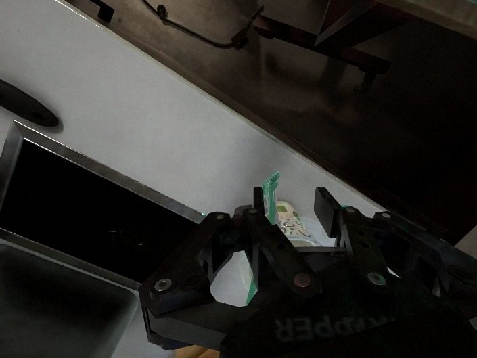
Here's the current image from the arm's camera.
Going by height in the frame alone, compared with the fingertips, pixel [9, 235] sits lower.
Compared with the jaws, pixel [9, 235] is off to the left.
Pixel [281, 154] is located 14.0 centimetres from the end effector's fingertips.
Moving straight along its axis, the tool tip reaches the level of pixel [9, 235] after 13.3 centimetres.
